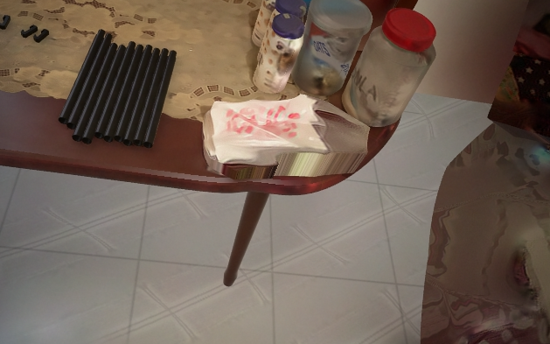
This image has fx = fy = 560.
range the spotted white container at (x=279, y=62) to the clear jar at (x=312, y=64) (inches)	3
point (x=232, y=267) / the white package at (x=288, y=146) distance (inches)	27
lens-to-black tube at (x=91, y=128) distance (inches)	37
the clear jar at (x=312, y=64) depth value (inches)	42
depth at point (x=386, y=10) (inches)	46
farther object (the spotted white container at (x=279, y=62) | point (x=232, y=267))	point (x=232, y=267)
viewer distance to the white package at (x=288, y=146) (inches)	37
